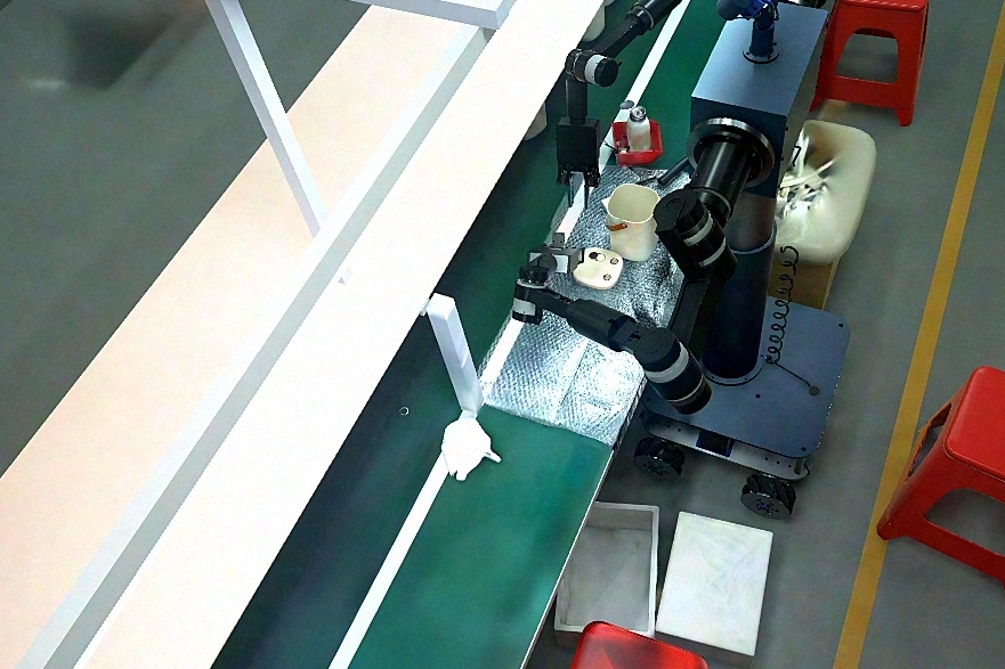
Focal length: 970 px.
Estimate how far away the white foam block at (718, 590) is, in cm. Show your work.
Actual size ≈ 24.9 cm
Edges: (665, 579), (762, 600)
Size in the image = √((762 − 665)² + (600 − 579)²) = 99 px
Distance from the camera = focal length × actual size ÷ size in the image = 970 × 24.9 ÷ 99 = 244.0 cm
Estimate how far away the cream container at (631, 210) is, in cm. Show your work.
Actual size ≈ 18.5 cm
Edges: (630, 259), (632, 183)
Size in the image = √((632 − 630)² + (259 − 183)²) = 76 px
Distance from the camera = focal length × actual size ÷ size in the image = 970 × 18.5 ÷ 76 = 236.1 cm
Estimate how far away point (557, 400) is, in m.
2.129
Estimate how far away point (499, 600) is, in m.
1.898
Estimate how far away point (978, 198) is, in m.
3.276
